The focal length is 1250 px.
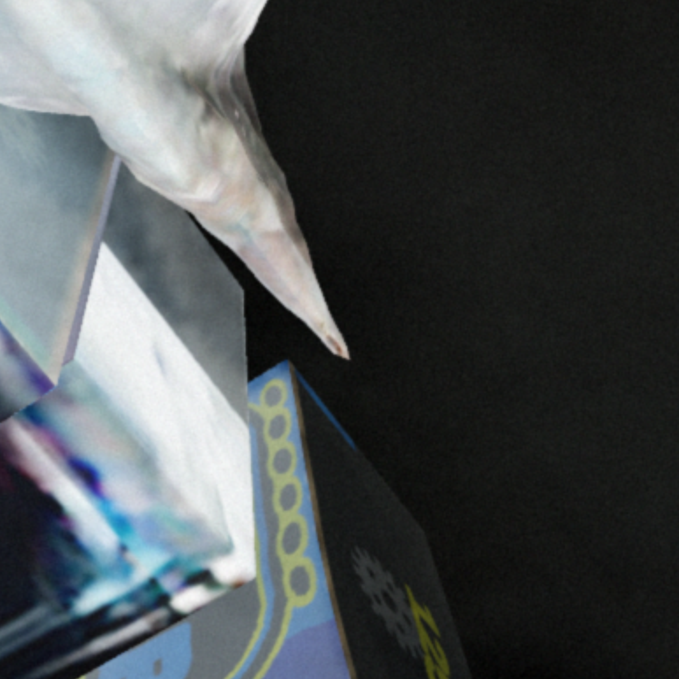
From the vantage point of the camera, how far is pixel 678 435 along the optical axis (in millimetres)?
460

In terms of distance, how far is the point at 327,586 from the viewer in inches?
9.99

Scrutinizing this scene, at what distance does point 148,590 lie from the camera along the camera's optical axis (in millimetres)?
222

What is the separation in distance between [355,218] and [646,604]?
197 millimetres

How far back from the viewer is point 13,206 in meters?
0.215

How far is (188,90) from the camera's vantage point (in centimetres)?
17.3

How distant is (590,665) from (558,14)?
0.253m

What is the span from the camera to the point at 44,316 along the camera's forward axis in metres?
0.199

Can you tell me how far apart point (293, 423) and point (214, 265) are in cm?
5.3

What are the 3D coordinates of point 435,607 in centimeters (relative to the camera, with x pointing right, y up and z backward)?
(2.5, -7.0, -32.4)

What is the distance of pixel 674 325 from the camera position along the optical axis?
17.40 inches

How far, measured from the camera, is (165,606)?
8.82 inches

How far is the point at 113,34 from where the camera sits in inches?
6.28

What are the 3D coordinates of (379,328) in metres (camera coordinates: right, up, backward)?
(0.013, 0.003, -0.433)

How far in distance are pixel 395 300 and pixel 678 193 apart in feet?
0.315

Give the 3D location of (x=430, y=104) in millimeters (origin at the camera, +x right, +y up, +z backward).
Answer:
(28, 73, -403)
